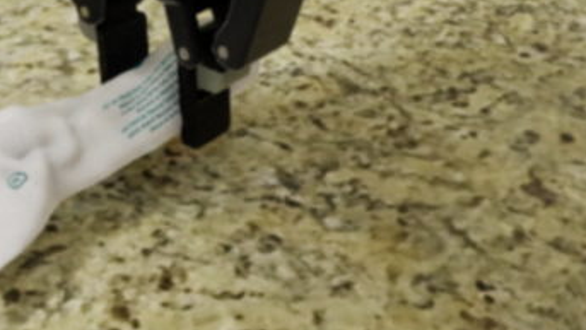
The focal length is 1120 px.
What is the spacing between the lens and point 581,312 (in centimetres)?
38.7

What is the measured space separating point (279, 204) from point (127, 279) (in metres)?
0.07

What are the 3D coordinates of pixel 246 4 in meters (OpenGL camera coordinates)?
(-0.015, 0.052, -0.362)

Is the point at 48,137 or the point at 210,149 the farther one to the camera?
the point at 210,149

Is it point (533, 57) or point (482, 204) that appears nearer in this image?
point (482, 204)

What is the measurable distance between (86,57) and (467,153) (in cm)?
18.1

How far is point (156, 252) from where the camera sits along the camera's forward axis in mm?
401

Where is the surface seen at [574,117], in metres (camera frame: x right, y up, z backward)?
(0.122, 0.021, -0.486)

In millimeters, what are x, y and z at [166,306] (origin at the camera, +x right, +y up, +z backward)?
(-43, -48, -378)

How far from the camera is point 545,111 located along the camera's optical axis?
48.8 cm

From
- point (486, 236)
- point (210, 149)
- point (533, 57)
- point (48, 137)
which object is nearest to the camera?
point (48, 137)

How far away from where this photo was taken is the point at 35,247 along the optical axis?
1.315 feet

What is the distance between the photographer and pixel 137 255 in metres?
0.40

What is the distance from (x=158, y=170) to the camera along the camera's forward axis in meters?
0.44

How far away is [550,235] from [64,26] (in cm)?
25.6

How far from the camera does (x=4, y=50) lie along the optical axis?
20.33 inches

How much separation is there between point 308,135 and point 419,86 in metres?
0.07

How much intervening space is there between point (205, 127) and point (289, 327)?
0.09 m

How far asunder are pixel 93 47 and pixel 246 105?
8.8 cm

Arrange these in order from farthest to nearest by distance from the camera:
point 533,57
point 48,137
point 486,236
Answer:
point 533,57
point 486,236
point 48,137

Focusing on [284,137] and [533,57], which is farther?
[533,57]

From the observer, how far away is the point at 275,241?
0.41 metres

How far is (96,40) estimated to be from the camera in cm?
43.1
